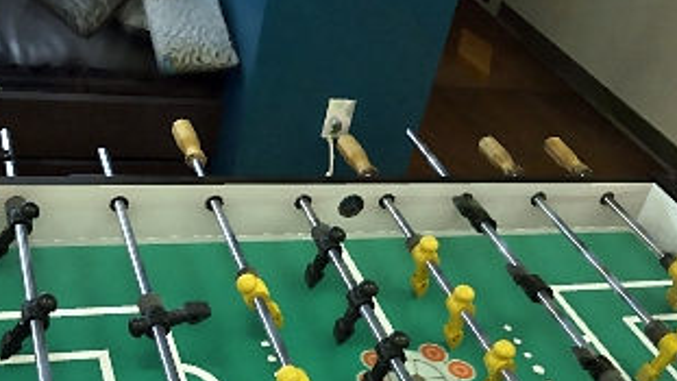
Q1. Could you estimate how far point (190,140) is from the camera? Round it.
A1. Approx. 5 ft.

Q2. Depth-wise, which is further back, point (44,131) or the foosball rod at (675,345)?
A2. Point (44,131).

Q3. How far does point (610,279) sit from point (44,131)? Round it.
A3. Approx. 5 ft.

Q4. Relative to the camera, is point (127,94) nearer than point (527,247)?
A4. Nope.

